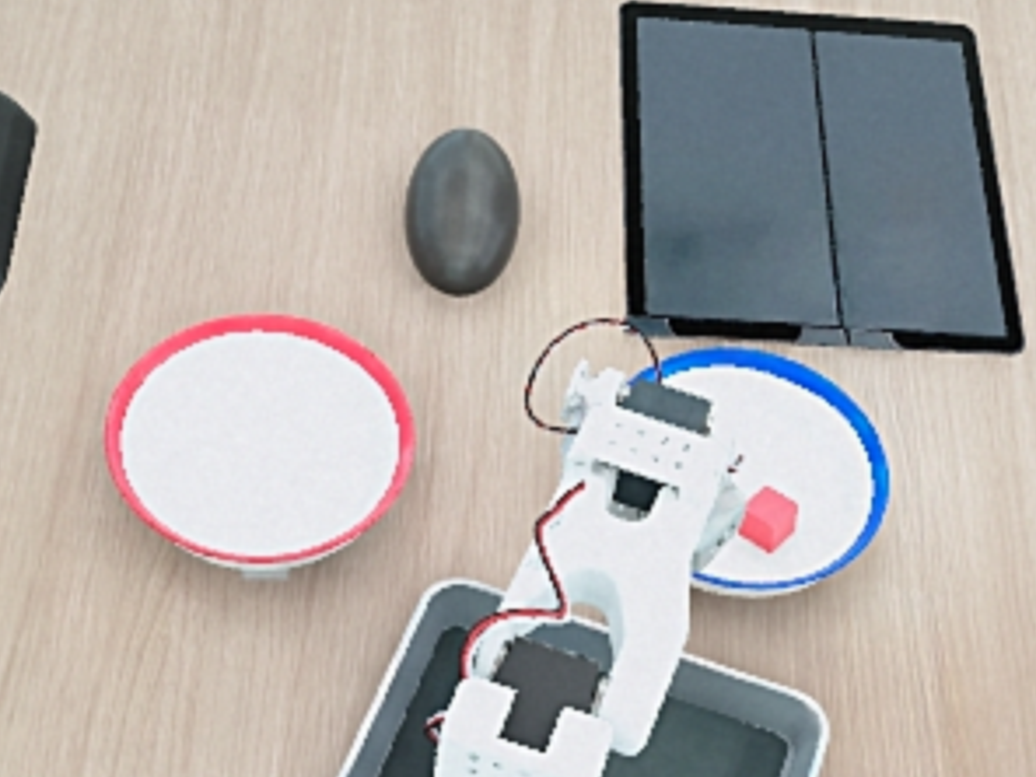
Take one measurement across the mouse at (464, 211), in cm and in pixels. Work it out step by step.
Actual size ≈ 6.1 cm
Opposite edges: (402, 211), (520, 211)
Apparent size = 520 - 402 = 118 px
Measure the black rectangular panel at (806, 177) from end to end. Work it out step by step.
Actual size ≈ 21.3 cm
Opposite edges: (623, 168), (1000, 187)
Apparent size = √((1000 - 623)² + (187 - 168)²) = 377 px
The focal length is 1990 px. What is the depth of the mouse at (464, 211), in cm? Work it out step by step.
Depth = focal length × actual size / apparent size = 1990 × 6.1 / 118 = 102.9 cm
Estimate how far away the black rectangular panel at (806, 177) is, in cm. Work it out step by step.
Depth = focal length × actual size / apparent size = 1990 × 21.3 / 377 = 112.4 cm
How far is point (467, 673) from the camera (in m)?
0.62
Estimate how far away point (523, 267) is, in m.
1.05
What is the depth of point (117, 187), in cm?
104.6
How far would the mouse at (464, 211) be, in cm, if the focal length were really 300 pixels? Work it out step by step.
Depth = focal length × actual size / apparent size = 300 × 6.1 / 118 = 15.5 cm
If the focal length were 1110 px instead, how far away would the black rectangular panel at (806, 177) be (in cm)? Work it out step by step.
Depth = focal length × actual size / apparent size = 1110 × 21.3 / 377 = 62.7 cm
